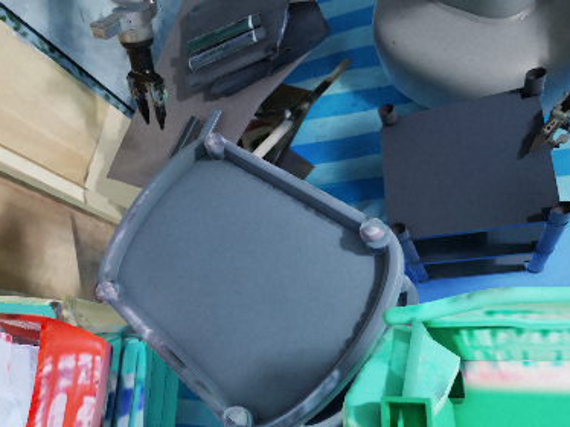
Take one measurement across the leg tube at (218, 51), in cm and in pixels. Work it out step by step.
Actual span ≈ 20.3 cm
Edge pixels: (190, 65), (264, 31)
Span in pixels = √((264 - 190)² + (65 - 31)²) = 81 px
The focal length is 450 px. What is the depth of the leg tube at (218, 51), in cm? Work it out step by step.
Distance = focal length · actual span / span in pixels = 450 · 20.3 / 81 = 112.8 cm
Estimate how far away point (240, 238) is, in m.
0.665
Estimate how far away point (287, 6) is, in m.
1.059
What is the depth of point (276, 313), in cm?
60.2
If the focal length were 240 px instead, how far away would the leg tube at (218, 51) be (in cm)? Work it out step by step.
Distance = focal length · actual span / span in pixels = 240 · 20.3 / 81 = 60.1 cm
